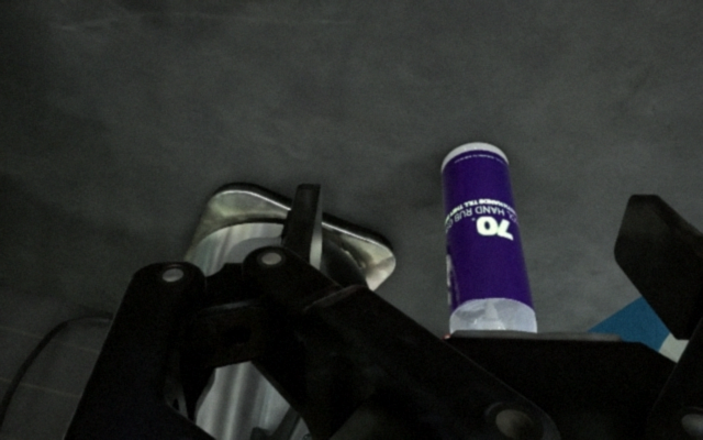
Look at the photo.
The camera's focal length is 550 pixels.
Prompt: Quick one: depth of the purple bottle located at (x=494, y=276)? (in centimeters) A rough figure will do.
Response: That's 30 centimeters.

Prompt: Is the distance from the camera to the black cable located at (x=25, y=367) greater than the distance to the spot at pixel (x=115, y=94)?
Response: yes

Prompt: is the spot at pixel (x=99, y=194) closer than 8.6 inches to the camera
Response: no

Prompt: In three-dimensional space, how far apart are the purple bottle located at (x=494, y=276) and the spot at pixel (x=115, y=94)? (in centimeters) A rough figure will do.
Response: Roughly 28 centimeters.

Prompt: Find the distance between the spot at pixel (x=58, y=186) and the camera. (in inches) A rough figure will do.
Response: Depth: 18 inches.

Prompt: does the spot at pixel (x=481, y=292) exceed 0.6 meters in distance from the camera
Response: no

